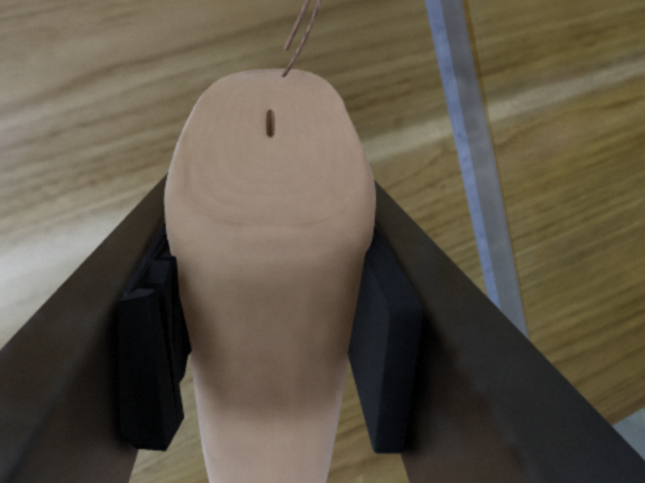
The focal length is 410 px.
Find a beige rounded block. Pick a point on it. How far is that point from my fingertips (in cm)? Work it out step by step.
Where the fingertips would meet: pixel (267, 208), depth ≈ 8.5 cm
Beige rounded block: pixel (282, 230), depth ≈ 4.3 cm
Ahead = object depth - fingertip depth = 4.3 - 8.5 = -4.2 cm
Right of the fingertips ≈ 0.2 cm
Down from the fingertips ≈ 0.0 cm
Distance = √(ahead² + right² + down²) = √((-4.2)² + 0.2² + 0.0²) = 4.2 cm
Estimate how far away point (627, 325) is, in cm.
25.9
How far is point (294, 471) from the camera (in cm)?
6.7
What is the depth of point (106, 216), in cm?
17.2
